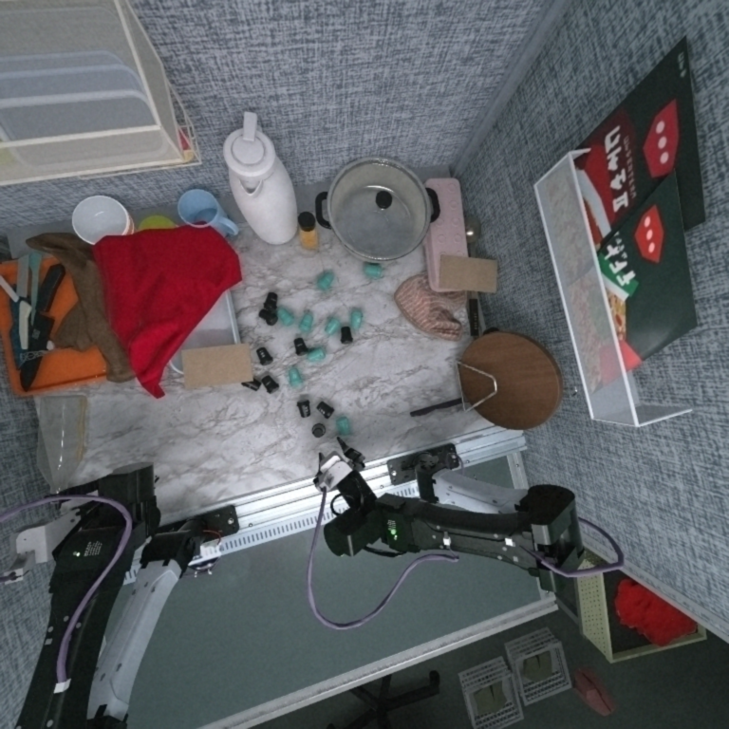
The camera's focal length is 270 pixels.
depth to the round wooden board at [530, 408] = 630 millimetres
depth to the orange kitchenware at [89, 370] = 675 millimetres
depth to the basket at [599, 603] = 742 millimetres
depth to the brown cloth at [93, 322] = 662 millimetres
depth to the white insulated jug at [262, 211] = 584 millimetres
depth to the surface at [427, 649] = 758 millimetres
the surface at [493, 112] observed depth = 620 millimetres
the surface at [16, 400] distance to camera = 660 millimetres
